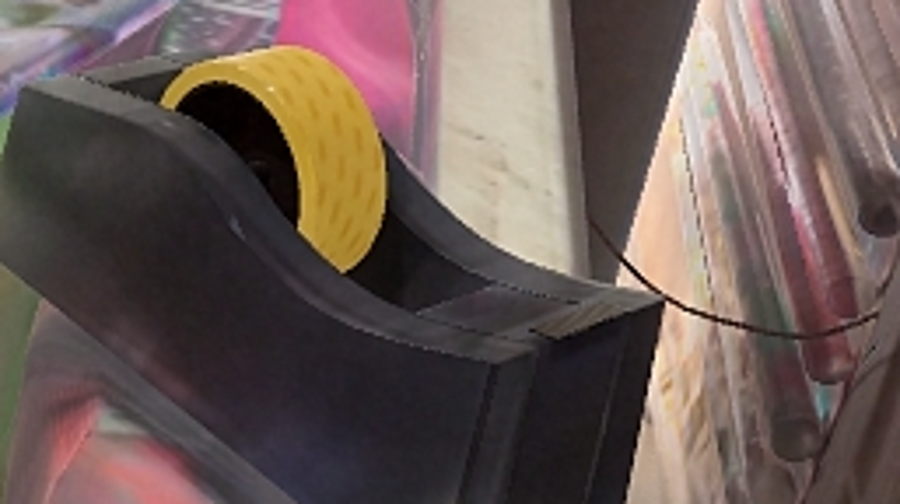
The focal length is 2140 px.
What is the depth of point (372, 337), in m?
0.39
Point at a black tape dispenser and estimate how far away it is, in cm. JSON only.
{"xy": [460, 477], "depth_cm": 38.2}
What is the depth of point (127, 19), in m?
0.58
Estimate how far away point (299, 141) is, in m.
0.42
